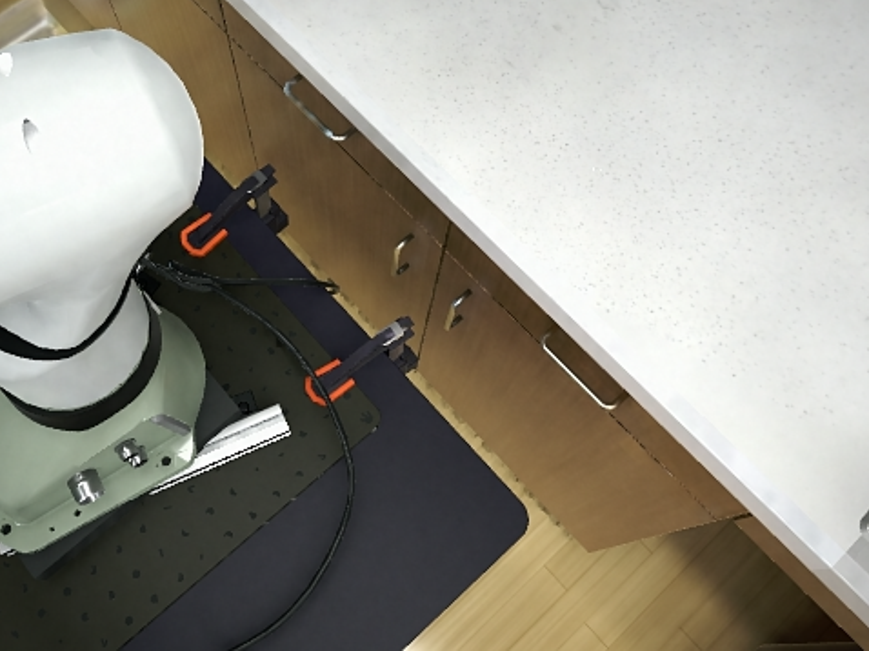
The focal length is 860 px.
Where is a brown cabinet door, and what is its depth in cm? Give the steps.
Location: (566, 439)
Edges: (431, 314), (652, 536)
Size in the image = sqrt((652 - 431)**2 + (536 - 314)**2) = 313 px
Physical size ~ 42.9 cm
Depth = focal length * physical size / size in the image = 860 * 42.9 / 313 = 117.9 cm
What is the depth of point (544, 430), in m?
1.221
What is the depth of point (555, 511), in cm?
146.8
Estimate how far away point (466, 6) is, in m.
0.951
